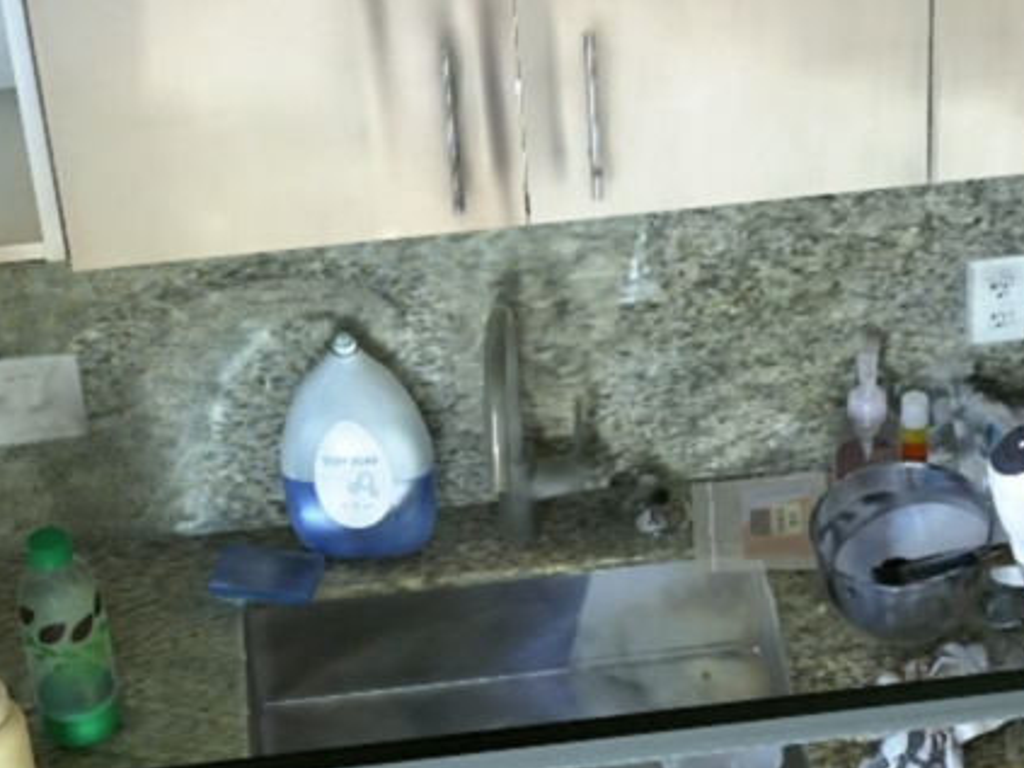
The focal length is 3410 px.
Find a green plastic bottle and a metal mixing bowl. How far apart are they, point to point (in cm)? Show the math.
Green plastic bottle: at (59, 657), depth: about 339.0 cm
Metal mixing bowl: at (867, 616), depth: about 348.3 cm
Difference across the image: about 80.9 cm
Depth difference = 348.3 - 339.0 = 9.3 cm
Straight-line distance = sqrt(difference across the image^2 + depth difference^2) = sqrt(80.9^2 + 9.3^2) = 81.4 cm
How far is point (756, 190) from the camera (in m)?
3.177
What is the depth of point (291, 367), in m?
3.606
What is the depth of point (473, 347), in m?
3.624
